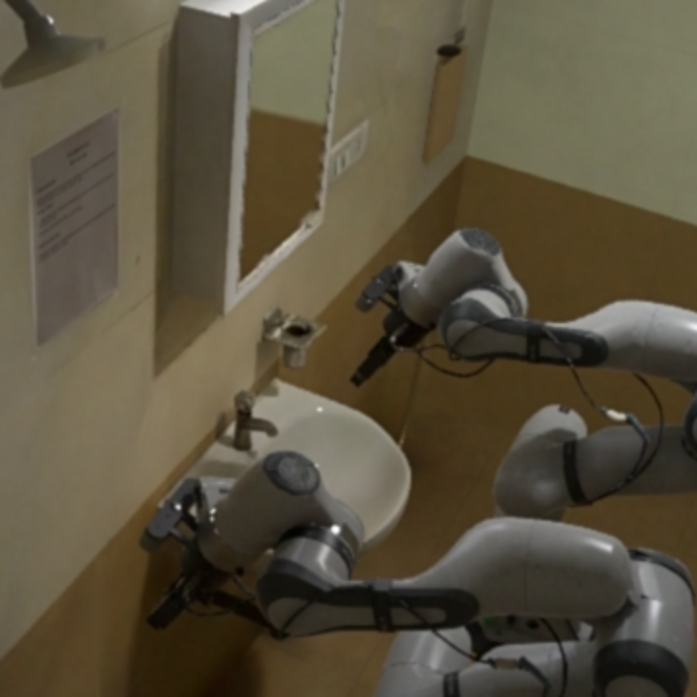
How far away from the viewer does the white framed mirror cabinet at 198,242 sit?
Roughly 2.03 metres.
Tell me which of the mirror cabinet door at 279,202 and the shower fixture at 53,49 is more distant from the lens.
My answer is the mirror cabinet door.
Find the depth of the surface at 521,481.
Approximately 1.96 metres.
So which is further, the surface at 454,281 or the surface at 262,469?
The surface at 454,281, I'd say.
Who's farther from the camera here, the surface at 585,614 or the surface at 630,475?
The surface at 630,475, it's more distant.
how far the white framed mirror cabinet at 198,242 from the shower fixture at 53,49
Straight line: 0.93 metres.
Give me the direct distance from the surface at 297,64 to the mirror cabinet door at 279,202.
The distance is about 0.24 metres.
